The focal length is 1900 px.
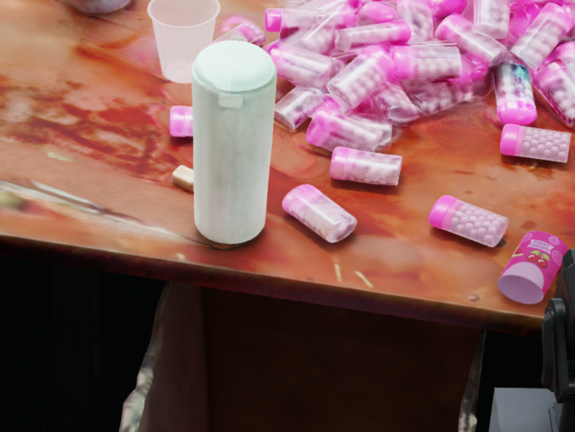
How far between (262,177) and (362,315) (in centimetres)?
29.4

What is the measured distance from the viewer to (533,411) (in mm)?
1510

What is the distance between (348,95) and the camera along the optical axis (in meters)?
1.762

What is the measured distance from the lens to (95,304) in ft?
6.510

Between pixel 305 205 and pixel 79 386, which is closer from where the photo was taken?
pixel 305 205

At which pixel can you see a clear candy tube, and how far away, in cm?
[478,220], 165.9 cm

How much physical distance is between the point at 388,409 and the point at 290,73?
0.371 metres

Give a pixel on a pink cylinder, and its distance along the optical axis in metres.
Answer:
[535,253], 1.614 metres

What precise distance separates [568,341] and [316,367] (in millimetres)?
557

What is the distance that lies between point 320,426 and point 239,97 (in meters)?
0.534

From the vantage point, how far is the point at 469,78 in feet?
6.023

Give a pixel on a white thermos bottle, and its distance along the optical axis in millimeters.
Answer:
(239,205), 1623 millimeters

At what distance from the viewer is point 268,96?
156.2 cm

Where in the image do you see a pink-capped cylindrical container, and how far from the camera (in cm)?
(552, 31), 182.1 cm

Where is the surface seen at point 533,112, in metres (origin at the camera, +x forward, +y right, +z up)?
(1.794, 0.232, 0.098)

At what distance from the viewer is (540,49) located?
1821mm

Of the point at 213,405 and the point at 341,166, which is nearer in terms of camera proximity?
the point at 341,166

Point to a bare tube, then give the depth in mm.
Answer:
(355, 168), 1718 mm

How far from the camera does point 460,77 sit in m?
1.834

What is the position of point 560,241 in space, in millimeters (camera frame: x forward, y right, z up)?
(1632, 234, -22)

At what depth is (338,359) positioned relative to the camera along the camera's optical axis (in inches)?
75.04

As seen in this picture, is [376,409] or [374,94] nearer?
[374,94]
